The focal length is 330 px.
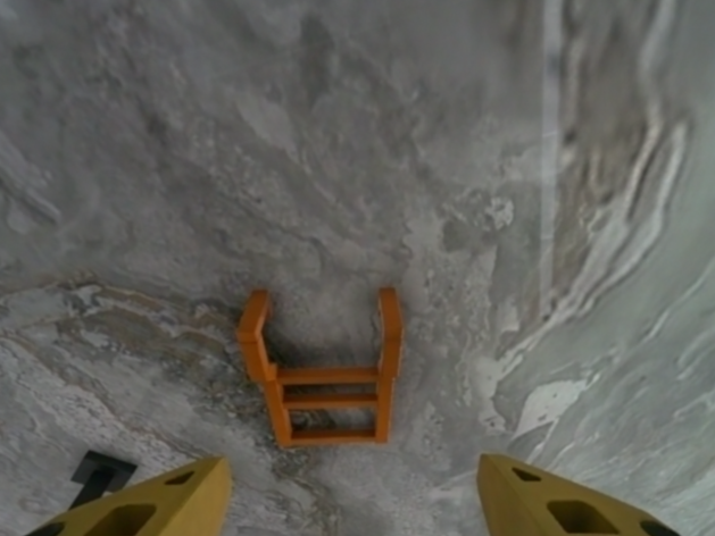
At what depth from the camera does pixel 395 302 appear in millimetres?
92

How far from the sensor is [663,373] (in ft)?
0.397

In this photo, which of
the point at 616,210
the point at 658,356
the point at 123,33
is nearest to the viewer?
the point at 123,33

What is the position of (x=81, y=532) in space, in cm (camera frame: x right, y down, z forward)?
(-5.4, 5.1, 6.4)

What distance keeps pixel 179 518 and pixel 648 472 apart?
201 mm

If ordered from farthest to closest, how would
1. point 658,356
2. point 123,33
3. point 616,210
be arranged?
point 658,356, point 616,210, point 123,33

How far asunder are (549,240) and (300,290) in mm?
74

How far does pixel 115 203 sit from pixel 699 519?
310 millimetres

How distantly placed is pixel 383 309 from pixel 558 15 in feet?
0.252

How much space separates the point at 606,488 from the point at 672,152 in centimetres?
16.4

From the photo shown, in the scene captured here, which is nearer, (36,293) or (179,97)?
(179,97)

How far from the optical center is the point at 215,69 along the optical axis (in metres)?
0.071

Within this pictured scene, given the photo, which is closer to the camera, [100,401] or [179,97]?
[179,97]

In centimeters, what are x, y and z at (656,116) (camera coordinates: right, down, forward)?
(7.2, -3.7, 7.8)

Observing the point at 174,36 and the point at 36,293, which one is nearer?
the point at 174,36

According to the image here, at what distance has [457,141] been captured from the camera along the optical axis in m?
0.080

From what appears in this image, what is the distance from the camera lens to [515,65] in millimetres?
72

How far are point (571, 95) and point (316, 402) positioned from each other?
0.114m

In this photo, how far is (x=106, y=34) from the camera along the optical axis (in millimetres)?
68

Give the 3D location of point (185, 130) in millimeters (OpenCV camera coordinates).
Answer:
(-40, -33, 77)

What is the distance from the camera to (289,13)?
0.220 feet

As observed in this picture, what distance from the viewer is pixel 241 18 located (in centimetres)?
6.7

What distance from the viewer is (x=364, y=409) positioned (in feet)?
0.415
